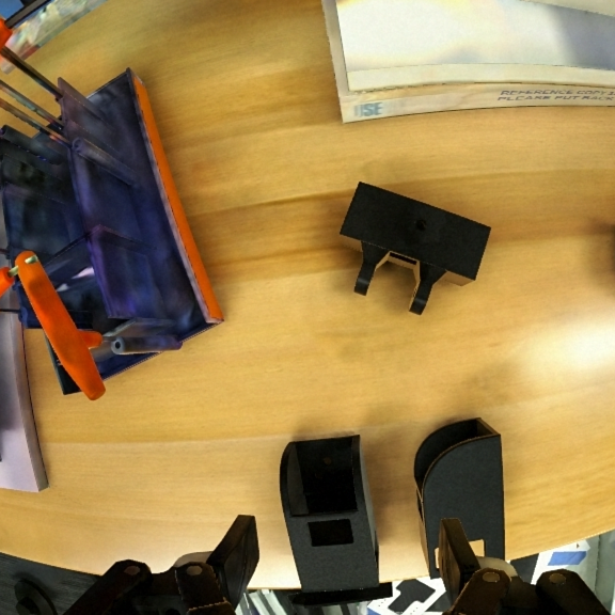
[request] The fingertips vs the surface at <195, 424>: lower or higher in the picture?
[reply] lower
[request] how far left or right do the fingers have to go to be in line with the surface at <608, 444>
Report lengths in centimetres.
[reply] right: 17.2
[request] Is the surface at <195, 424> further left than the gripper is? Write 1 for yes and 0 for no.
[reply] 1
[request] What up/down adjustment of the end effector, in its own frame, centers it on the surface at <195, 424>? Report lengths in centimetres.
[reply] up: 1.3
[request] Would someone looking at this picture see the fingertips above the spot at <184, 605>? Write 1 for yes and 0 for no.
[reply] 1
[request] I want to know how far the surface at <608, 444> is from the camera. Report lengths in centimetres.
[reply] 24.5
